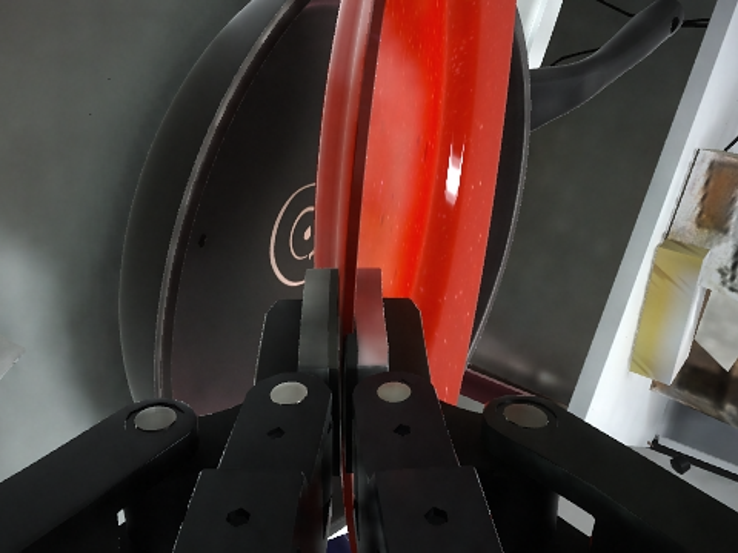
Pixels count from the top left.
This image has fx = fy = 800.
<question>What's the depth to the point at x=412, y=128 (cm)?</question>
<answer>26 cm</answer>
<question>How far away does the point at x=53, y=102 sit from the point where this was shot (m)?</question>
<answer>0.27 m</answer>
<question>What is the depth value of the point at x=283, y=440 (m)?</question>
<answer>0.11 m</answer>
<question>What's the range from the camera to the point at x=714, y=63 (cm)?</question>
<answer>117 cm</answer>
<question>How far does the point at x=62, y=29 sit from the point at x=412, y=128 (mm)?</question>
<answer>124 mm</answer>
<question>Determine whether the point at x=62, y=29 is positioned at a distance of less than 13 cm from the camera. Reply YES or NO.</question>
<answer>NO</answer>
